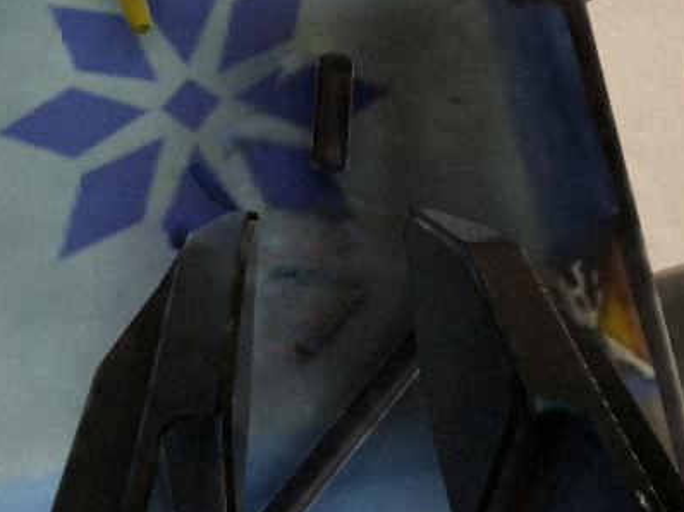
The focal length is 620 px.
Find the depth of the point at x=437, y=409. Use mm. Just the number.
87
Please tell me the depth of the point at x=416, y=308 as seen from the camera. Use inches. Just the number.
3.9
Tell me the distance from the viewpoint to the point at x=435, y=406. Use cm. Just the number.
8.7
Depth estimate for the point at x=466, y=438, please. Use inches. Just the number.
2.9
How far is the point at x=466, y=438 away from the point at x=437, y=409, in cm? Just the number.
1.3
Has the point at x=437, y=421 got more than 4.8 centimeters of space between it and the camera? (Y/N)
Y
